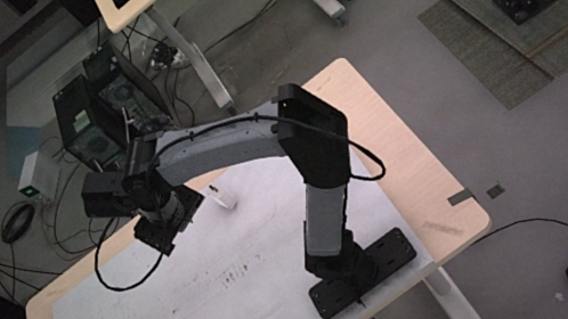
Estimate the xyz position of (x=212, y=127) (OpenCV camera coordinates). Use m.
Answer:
(-0.092, -0.042, 0.872)

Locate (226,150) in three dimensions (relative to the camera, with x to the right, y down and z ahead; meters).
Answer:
(-0.074, -0.011, 0.869)

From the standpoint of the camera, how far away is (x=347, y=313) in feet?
3.85

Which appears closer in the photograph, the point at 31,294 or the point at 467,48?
the point at 467,48

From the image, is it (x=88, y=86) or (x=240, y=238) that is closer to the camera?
(x=240, y=238)

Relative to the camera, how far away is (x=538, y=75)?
6.789 ft

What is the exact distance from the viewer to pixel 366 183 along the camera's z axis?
1308mm

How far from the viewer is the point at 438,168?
1.27m

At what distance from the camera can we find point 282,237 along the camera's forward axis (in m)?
1.34

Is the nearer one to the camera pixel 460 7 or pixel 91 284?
pixel 91 284

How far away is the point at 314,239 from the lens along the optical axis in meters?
1.03

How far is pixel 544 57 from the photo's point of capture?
2096 mm

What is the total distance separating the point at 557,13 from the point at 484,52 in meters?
0.25

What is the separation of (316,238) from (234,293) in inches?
14.11

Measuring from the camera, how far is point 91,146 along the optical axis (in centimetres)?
260.2

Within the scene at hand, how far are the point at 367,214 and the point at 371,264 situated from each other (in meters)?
0.15

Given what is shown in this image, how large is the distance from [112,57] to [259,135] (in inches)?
82.02
